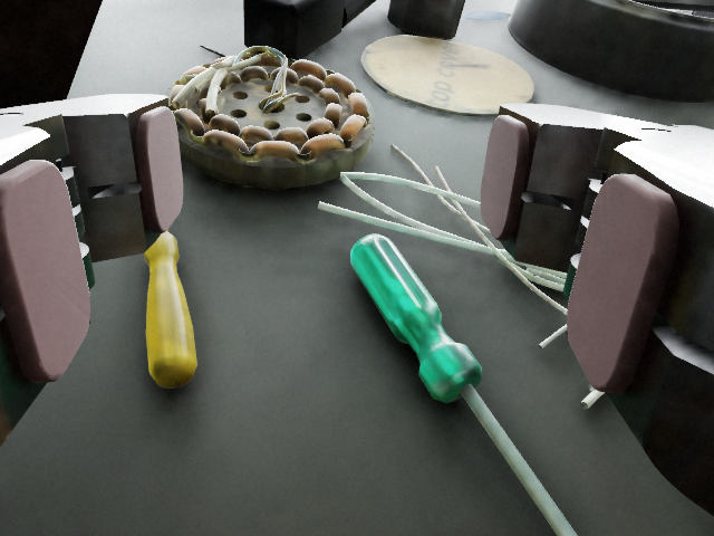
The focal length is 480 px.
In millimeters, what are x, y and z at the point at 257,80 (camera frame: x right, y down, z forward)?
(-68, -127, 323)

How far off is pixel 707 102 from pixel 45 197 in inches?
21.45

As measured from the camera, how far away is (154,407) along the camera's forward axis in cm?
17.9

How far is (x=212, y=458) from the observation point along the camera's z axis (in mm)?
169

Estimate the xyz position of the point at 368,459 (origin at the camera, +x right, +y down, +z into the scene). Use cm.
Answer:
(0.4, 7.0, 17.8)

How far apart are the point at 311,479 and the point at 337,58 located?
1.166ft

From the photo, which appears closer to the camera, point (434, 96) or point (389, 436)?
point (389, 436)

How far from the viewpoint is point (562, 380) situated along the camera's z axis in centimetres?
21.6

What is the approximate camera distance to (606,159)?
3.69 inches

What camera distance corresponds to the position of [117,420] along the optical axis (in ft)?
0.567

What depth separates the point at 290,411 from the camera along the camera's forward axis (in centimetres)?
18.6

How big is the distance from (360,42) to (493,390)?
14.08 inches

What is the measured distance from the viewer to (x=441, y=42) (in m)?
0.463

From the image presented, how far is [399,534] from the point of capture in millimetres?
162

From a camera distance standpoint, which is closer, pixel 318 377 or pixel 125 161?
pixel 125 161

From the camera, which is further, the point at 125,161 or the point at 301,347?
the point at 301,347

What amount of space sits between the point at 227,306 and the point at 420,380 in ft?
0.299
